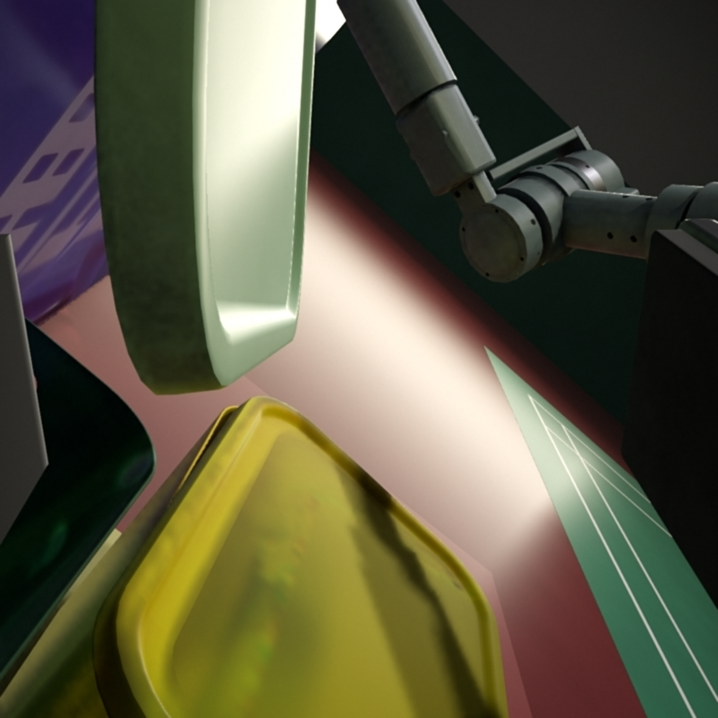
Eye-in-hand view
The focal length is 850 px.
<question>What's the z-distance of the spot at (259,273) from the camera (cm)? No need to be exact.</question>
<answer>26 centimetres.</answer>
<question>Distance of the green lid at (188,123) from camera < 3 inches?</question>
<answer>No.</answer>
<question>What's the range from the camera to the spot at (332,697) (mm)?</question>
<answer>385 millimetres.</answer>
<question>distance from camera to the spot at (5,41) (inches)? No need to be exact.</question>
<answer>31 inches.</answer>
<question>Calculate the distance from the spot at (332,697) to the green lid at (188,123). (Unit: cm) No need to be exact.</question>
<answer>33 centimetres.</answer>
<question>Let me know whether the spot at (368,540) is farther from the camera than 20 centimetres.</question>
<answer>Yes.</answer>
